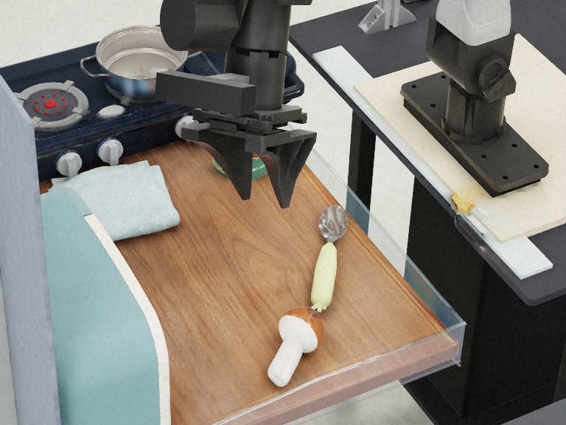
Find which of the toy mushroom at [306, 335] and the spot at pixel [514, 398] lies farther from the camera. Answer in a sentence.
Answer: Between the toy mushroom at [306, 335] and the spot at pixel [514, 398], the more distant from the lens is the spot at pixel [514, 398].
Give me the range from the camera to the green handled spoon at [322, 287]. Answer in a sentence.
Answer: The range from the camera to the green handled spoon at [322, 287] is 1.60 metres.
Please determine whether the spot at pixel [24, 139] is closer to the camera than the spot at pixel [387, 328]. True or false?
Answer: True
